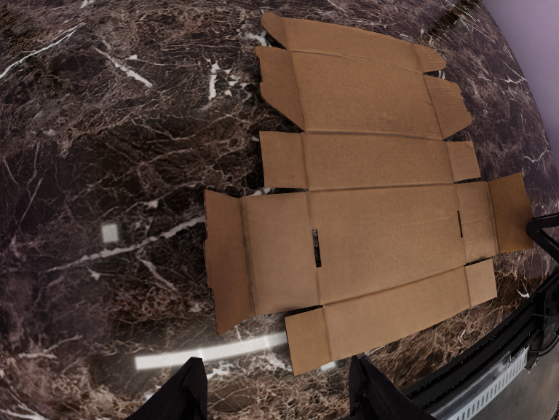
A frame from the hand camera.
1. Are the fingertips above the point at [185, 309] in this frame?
no
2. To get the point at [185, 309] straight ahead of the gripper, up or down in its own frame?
down
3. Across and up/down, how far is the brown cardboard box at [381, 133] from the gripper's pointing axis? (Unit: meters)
right 0.099 meters, up 0.067 meters
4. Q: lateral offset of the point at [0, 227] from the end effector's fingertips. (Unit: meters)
left 0.241 meters
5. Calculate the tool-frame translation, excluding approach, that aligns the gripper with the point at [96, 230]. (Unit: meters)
left 0.136 meters, up 0.011 meters
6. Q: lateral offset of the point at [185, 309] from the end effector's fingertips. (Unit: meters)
left 0.067 meters
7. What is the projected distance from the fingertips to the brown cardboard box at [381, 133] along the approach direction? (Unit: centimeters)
18.7 centimeters
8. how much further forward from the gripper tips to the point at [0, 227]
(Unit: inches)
2.8 inches
